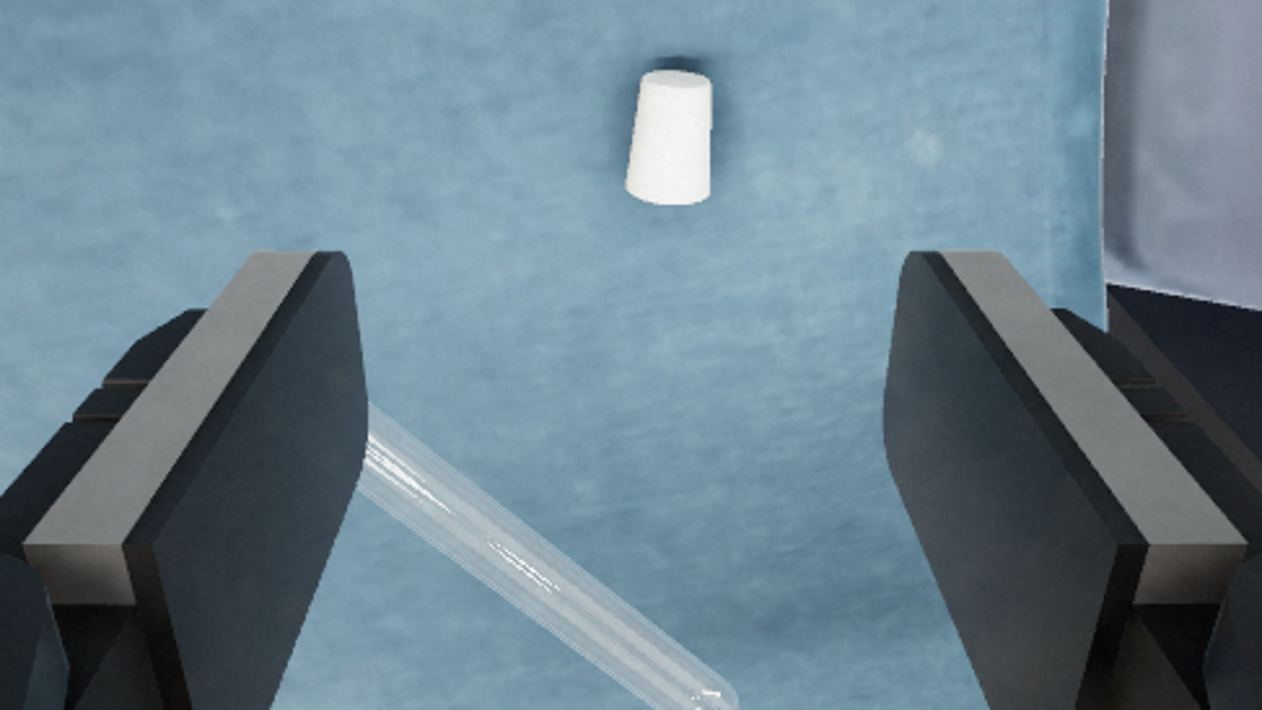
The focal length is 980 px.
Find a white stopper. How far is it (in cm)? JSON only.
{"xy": [656, 143], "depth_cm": 22.1}
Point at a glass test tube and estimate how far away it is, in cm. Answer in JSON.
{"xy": [413, 496], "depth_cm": 26.4}
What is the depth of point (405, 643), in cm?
31.6
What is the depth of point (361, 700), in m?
0.33
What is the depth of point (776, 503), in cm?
29.2
